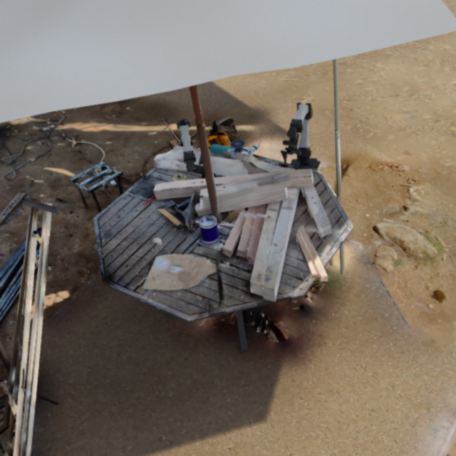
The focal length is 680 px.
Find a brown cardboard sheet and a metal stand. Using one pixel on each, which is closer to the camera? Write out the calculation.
Brown cardboard sheet: pixel (182, 271), depth: about 398.2 cm
Metal stand: pixel (83, 185), depth: about 556.5 cm
Depths: 398.2 < 556.5
Closer: brown cardboard sheet
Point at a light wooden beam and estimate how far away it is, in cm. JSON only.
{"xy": [184, 189], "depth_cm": 449.0}
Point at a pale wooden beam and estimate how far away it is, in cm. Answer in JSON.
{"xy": [285, 224], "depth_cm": 406.4}
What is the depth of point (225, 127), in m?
6.353
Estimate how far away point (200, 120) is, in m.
3.899
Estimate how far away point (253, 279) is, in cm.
372.5
